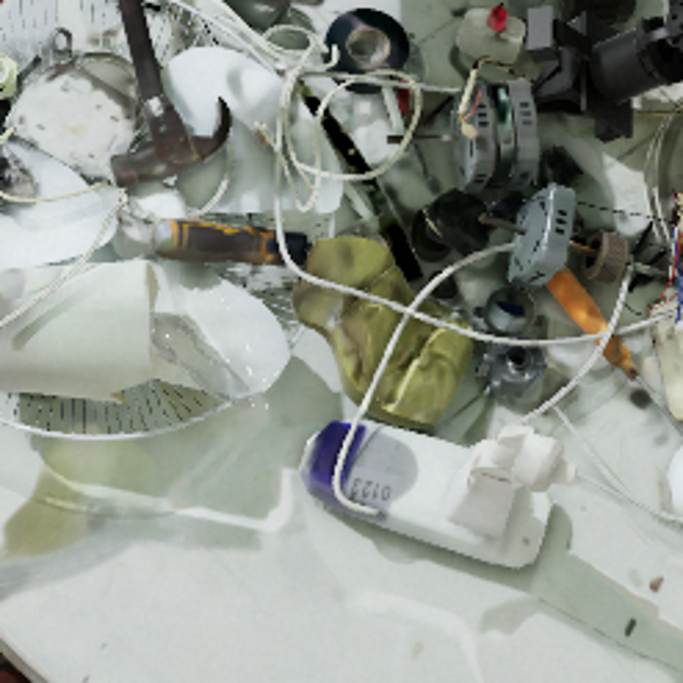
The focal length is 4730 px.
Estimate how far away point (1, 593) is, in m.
3.989
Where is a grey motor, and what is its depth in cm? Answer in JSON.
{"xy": [510, 109], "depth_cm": 419.7}
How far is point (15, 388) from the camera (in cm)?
399.2
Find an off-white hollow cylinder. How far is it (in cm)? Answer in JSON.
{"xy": [95, 330], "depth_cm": 396.1}
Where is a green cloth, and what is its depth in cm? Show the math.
Position in the image: (421, 399)
Edge pixels: (387, 361), (456, 392)
Size in pixels = √((456 − 387)² + (392 − 361)²) = 76 px
Physical size ≈ 6.6 cm
Distance from the camera = focal length × physical size ÷ size in pixels = 4730 × 6.6 ÷ 76 = 410.8 cm
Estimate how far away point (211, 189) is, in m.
4.144
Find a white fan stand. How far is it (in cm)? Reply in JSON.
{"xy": [496, 512], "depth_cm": 403.2}
